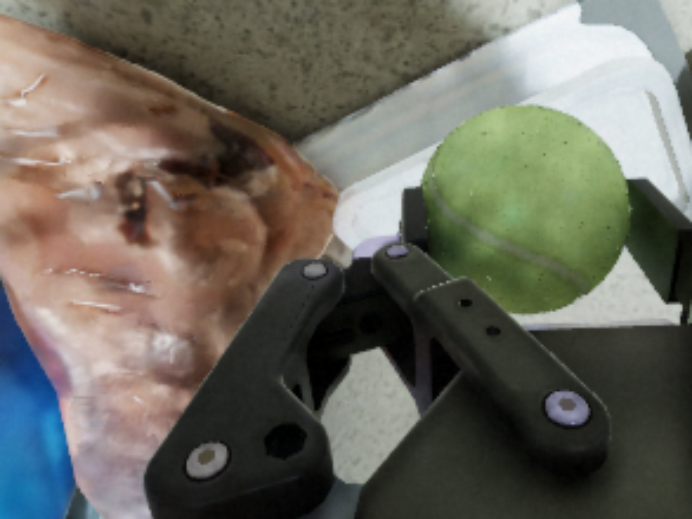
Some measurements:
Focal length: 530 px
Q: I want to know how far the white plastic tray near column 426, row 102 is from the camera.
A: 28.9 centimeters
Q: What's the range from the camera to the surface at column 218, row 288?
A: 33.2 centimeters
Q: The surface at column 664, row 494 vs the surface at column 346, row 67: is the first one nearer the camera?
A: yep
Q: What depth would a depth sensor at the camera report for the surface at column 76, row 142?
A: 27.9 centimeters
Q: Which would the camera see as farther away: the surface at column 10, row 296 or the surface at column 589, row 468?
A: the surface at column 10, row 296
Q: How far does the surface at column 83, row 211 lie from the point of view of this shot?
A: 28.5 centimeters
